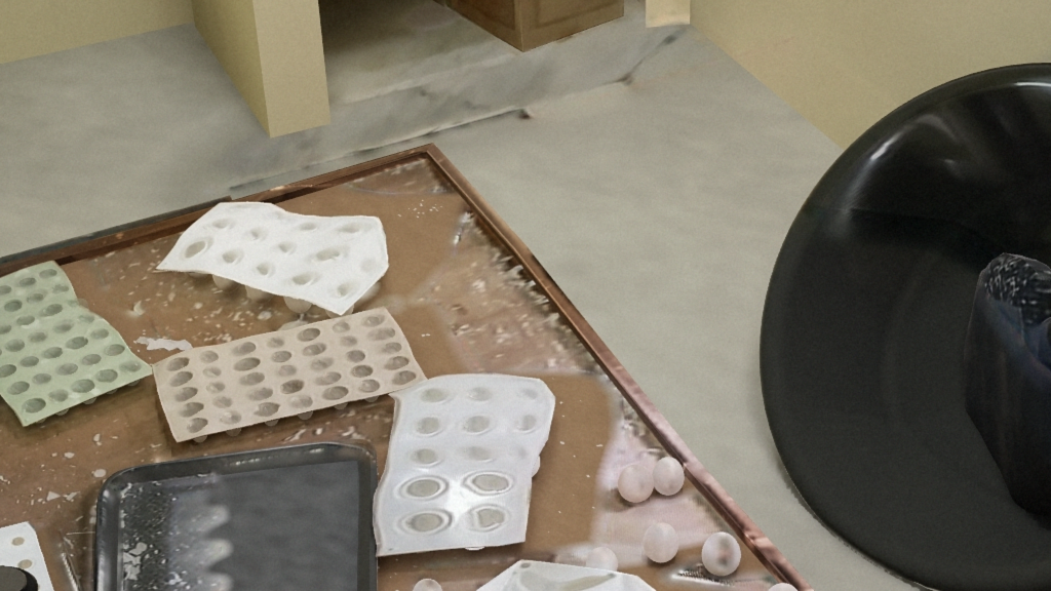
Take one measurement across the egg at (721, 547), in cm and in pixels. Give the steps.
Physical size ~ 4.7 cm
Endpoints: (721, 532), (721, 575)
Size in the image = 575 - 532 = 43 px
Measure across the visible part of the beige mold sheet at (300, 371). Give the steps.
Physical size ~ 31.4 cm
Endpoints: (161, 403), (409, 347)
Size in the image = sqrt((409 - 161)**2 + (403 - 347)**2) = 254 px
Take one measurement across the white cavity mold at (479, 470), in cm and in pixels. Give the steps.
Physical size ~ 17.3 cm
Endpoints: (387, 457), (531, 478)
Size in the image = sqrt((531 - 387)**2 + (478 - 457)**2) = 146 px
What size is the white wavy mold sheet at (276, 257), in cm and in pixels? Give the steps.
Physical size ~ 29.5 cm
Endpoints: (175, 244), (385, 272)
Size in the image = sqrt((385 - 175)**2 + (272 - 244)**2) = 212 px
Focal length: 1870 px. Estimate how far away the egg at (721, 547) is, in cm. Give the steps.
Distance = focal length * physical size / size in the image = 1870 * 4.7 / 43 = 204.4 cm
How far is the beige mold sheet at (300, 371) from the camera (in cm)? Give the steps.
Distance = focal length * physical size / size in the image = 1870 * 31.4 / 254 = 231.2 cm
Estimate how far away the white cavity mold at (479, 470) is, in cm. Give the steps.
Distance = focal length * physical size / size in the image = 1870 * 17.3 / 146 = 221.6 cm
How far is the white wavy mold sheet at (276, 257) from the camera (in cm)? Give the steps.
Distance = focal length * physical size / size in the image = 1870 * 29.5 / 212 = 260.2 cm
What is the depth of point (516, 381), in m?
2.295
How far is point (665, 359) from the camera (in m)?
3.144
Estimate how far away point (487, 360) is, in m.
2.378
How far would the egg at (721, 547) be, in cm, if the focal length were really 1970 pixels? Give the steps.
Distance = focal length * physical size / size in the image = 1970 * 4.7 / 43 = 215.3 cm
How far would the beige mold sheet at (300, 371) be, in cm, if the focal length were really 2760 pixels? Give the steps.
Distance = focal length * physical size / size in the image = 2760 * 31.4 / 254 = 341.2 cm
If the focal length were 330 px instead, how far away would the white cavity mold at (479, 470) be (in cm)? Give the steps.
Distance = focal length * physical size / size in the image = 330 * 17.3 / 146 = 39.1 cm
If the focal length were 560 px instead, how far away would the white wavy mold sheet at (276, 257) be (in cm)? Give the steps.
Distance = focal length * physical size / size in the image = 560 * 29.5 / 212 = 77.9 cm
